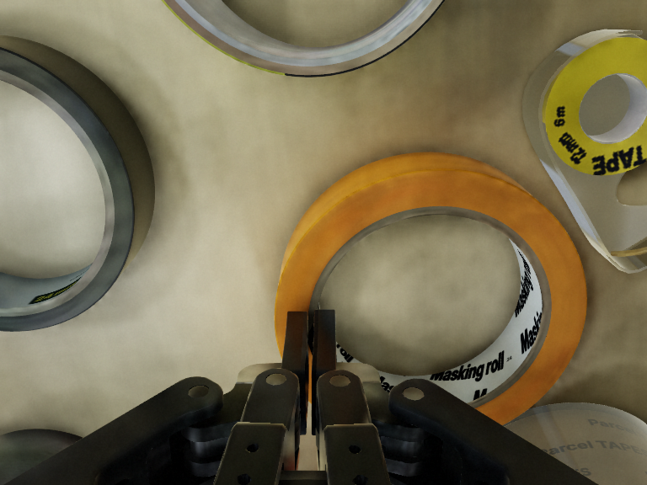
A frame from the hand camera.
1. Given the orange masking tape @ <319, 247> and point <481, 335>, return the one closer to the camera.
The nearer one is the orange masking tape @ <319, 247>.
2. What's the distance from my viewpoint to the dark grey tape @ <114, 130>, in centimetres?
Depth: 18 cm.
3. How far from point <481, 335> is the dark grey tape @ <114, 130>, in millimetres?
It comes to 153 mm.
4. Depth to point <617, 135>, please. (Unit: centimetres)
Around 19 cm.
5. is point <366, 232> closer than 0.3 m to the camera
Yep
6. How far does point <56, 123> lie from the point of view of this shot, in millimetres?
About 196 mm from the camera.
